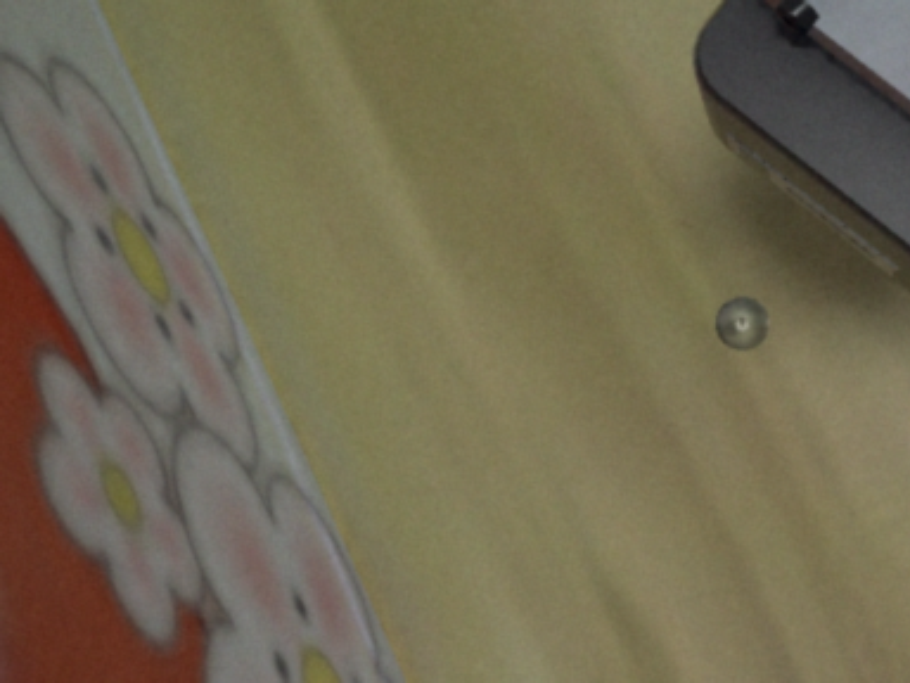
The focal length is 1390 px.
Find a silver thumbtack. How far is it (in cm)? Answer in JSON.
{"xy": [735, 330], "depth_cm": 26.7}
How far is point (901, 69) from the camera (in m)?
0.141
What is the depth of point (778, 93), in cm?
14.9
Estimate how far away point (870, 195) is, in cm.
14.7
